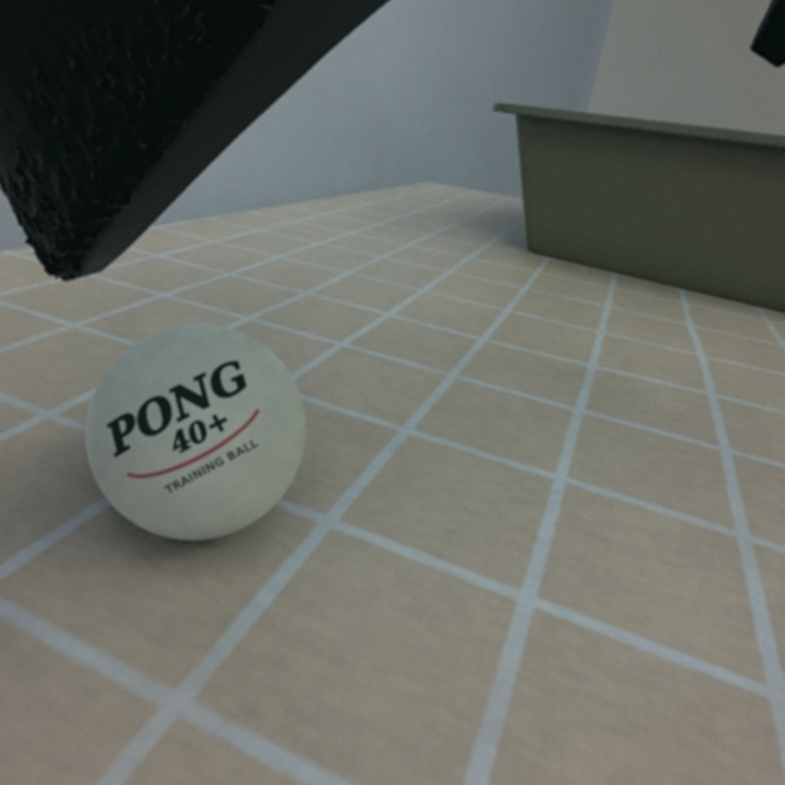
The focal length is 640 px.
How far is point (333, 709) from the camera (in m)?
0.09
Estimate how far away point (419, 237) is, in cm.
44.3
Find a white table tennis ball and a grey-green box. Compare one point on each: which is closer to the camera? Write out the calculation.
White table tennis ball: pixel (202, 390), depth ≈ 10.4 cm
Grey-green box: pixel (660, 192), depth ≈ 37.1 cm
Depths: 10.4 < 37.1
Answer: white table tennis ball
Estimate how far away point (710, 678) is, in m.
0.11
